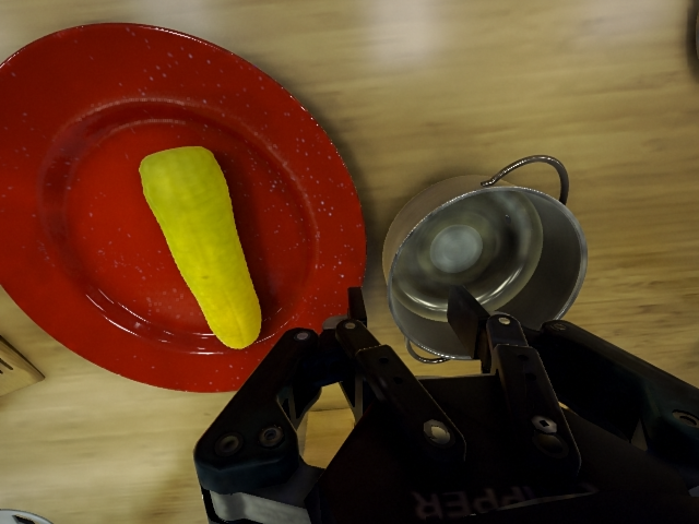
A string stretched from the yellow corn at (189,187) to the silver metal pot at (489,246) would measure twenty-one centimetres.
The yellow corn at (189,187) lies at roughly eighteen centimetres from the camera.
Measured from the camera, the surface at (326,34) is eighteen centimetres away.
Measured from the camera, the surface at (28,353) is twenty-eight centimetres away.
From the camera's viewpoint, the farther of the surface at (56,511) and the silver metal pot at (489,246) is the surface at (56,511).
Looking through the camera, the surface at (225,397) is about thirty-one centimetres away.
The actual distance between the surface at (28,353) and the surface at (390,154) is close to thirty-five centimetres.
